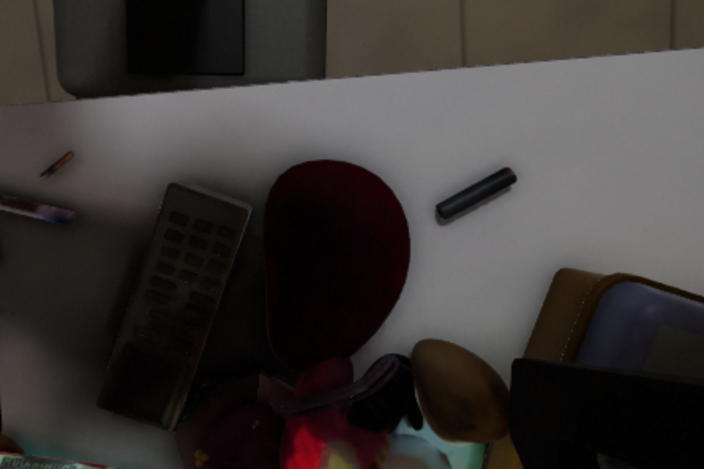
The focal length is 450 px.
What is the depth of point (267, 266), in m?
0.242
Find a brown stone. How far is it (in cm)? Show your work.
Position in the image: (455, 373)
Edge pixels: (417, 396), (505, 384)
Apparent size = sqrt((505 - 417)**2 + (396 - 384)**2) = 89 px
True size ~ 4.7 cm
Depth = focal length * true size / apparent size = 450 * 4.7 / 89 = 23.8 cm
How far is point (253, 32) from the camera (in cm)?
76.3
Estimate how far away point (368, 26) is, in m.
0.958
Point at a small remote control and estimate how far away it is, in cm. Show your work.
Position in the image: (194, 292)
Edge pixels: (135, 419), (211, 191)
Apparent size = sqrt((211 - 135)**2 + (419 - 191)**2) = 240 px
True size ~ 13.5 cm
Depth = focal length * true size / apparent size = 450 * 13.5 / 240 = 25.3 cm
